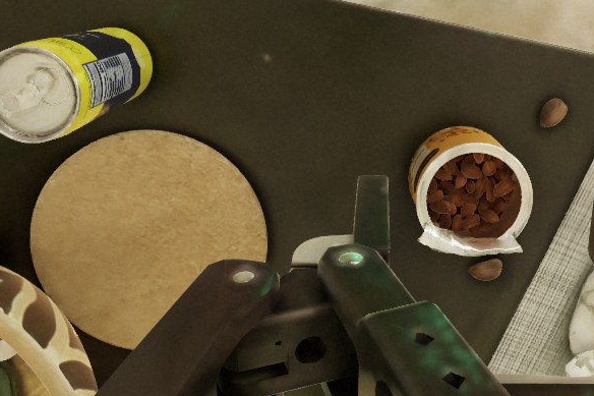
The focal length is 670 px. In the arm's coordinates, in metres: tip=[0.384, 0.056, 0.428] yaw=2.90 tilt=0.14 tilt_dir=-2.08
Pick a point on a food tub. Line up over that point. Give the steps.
Food tub: at (441, 143)
Spot straight below the gripper: (390, 57)
Offset right in the picture ~ 0.037 m
Offset up in the picture ~ -0.060 m
Picture right, in the arm's axes = (cos(yaw), sin(yaw)) = (cos(2.90), sin(2.90)) = (-0.971, 0.239)
Picture up, in the arm's axes = (-sin(yaw), cos(yaw)) = (-0.239, -0.971)
Move = offset right * picture right + offset up * picture up = 0.037 * (-0.971, 0.239) + (-0.060) * (-0.239, -0.971) = (-0.022, 0.067) m
Goal = tip + move = (0.384, 0.056) + (-0.022, 0.067) = (0.362, 0.123) m
Distance to move = sqrt((-0.022)**2 + 0.067**2) = 0.071 m
Lined up before the move (within 0.02 m)? 0.071 >= 0.02, so no
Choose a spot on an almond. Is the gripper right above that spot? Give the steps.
Almond: at (551, 115)
Spot straight below the gripper: (390, 57)
Offset right in the picture ~ 0.128 m
Offset up in the picture ~ -0.044 m
Picture right, in the arm's axes = (cos(yaw), sin(yaw)) = (cos(2.90), sin(2.90)) = (-0.971, 0.239)
Picture up, in the arm's axes = (-sin(yaw), cos(yaw)) = (-0.239, -0.971)
Move = offset right * picture right + offset up * picture up = 0.128 * (-0.971, 0.239) + (-0.044) * (-0.239, -0.971) = (-0.114, 0.073) m
Goal = tip + move = (0.384, 0.056) + (-0.114, 0.073) = (0.270, 0.129) m
Distance to move = sqrt((-0.114)**2 + 0.073**2) = 0.135 m
Lined up (within 0.02 m)? 0.135 >= 0.02, so no
